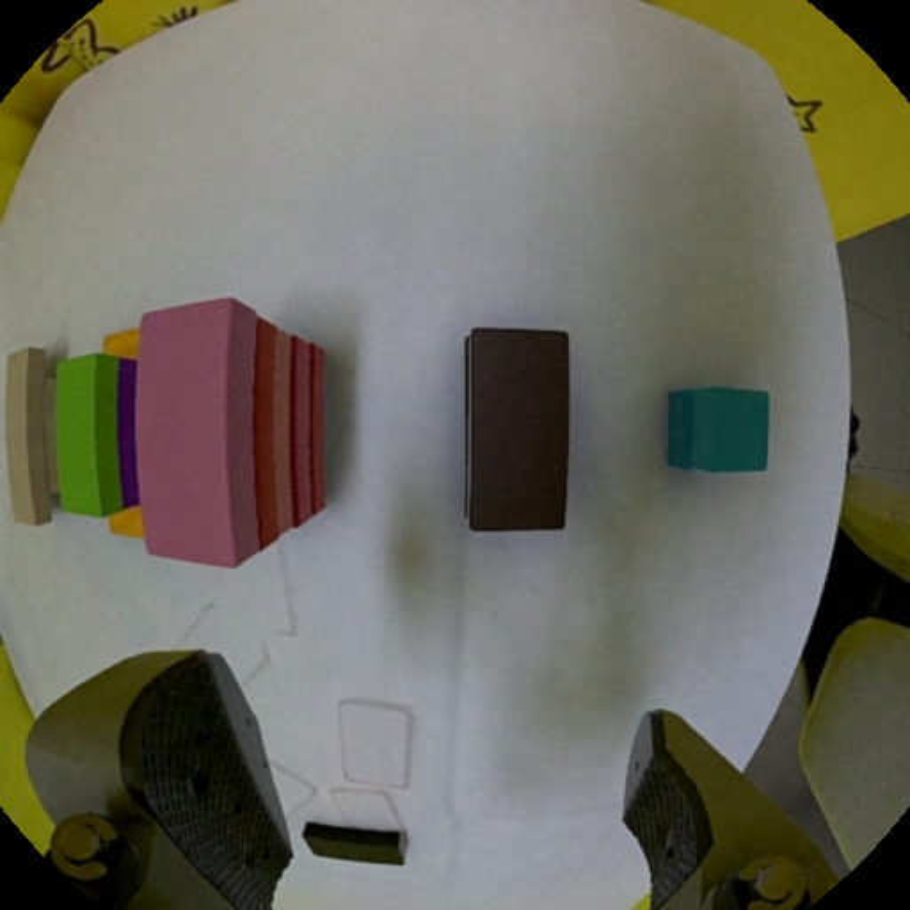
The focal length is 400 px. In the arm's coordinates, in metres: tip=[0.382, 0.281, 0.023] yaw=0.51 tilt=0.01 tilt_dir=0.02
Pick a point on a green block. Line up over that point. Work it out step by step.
Green block: at (93, 432)
Where the gripper would land: (449, 587)
Gap right in the picture: about -0.125 m
Gap up in the picture: about 0.061 m
Picture right, in the arm's axes = (cos(yaw), sin(yaw)) = (cos(0.51), sin(0.51)) = (0.873, 0.488)
Picture up, in the arm's axes = (-sin(yaw), cos(yaw)) = (-0.488, 0.873)
Move = gap right * picture right + gap up * picture up = -0.125 * (0.873, 0.488) + 0.061 * (-0.488, 0.873) = (-0.139, -0.008) m
Target = tip + move = (0.382, 0.281) + (-0.139, -0.008) = (0.243, 0.273) m
Length of the move = sqrt((-0.139)^2 + (-0.008)^2) = 0.139 m
Lined up to begin with (within 0.02 m)? 0.139 >= 0.02, so no
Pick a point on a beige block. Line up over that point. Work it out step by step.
Beige block: at (16, 422)
Where the gripper would land: (449, 587)
Gap right in the picture: about -0.218 m
Gap up in the picture: about 0.068 m
Picture right, in the arm's axes = (cos(yaw), sin(yaw)) = (cos(0.51), sin(0.51)) = (0.873, 0.488)
Picture up, in the arm's axes = (-sin(yaw), cos(yaw)) = (-0.488, 0.873)
Move = gap right * picture right + gap up * picture up = -0.218 * (0.873, 0.488) + 0.068 * (-0.488, 0.873) = (-0.223, -0.047) m
Target = tip + move = (0.382, 0.281) + (-0.223, -0.047) = (0.159, 0.234) m
Length of the move = sqrt((-0.223)^2 + (-0.047)^2) = 0.228 m
Lined up to begin with (within 0.02 m)? 0.228 >= 0.02, so no
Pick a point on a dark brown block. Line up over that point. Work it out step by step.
Dark brown block: at (512, 448)
Where the gripper would land: (449, 587)
Gap right in the picture: about 0.019 m
Gap up in the picture: about 0.054 m
Picture right, in the arm's axes = (cos(yaw), sin(yaw)) = (cos(0.51), sin(0.51)) = (0.873, 0.488)
Picture up, in the arm's axes = (-sin(yaw), cos(yaw)) = (-0.488, 0.873)
Move = gap right * picture right + gap up * picture up = 0.019 * (0.873, 0.488) + 0.054 * (-0.488, 0.873) = (-0.010, 0.056) m
Target = tip + move = (0.382, 0.281) + (-0.010, 0.056) = (0.372, 0.337) m
Length of the move = sqrt((-0.010)^2 + 0.056^2) = 0.057 m
Lined up to begin with (within 0.02 m)? 0.057 >= 0.02, so no
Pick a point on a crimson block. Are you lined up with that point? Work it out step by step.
Crimson block: at (297, 439)
Where the gripper would land: (449, 587)
Gap right in the picture: about -0.045 m
Gap up in the picture: about 0.056 m
Picture right, in the arm's axes = (cos(yaw), sin(yaw)) = (cos(0.51), sin(0.51)) = (0.873, 0.488)
Picture up, in the arm's axes = (-sin(yaw), cos(yaw)) = (-0.488, 0.873)
Move = gap right * picture right + gap up * picture up = -0.045 * (0.873, 0.488) + 0.056 * (-0.488, 0.873) = (-0.067, 0.027) m
Target = tip + move = (0.382, 0.281) + (-0.067, 0.027) = (0.315, 0.308) m
Length of the move = sqrt((-0.067)^2 + 0.027^2) = 0.072 m
Lined up (within 0.02 m)? 0.072 >= 0.02, so no
